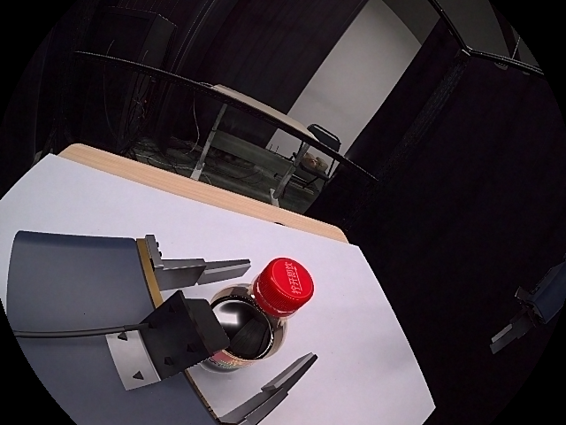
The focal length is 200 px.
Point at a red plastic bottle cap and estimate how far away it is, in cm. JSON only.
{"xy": [287, 292], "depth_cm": 9.4}
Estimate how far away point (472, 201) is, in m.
0.711
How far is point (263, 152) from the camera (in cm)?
166.9
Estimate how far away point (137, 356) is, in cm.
5.4
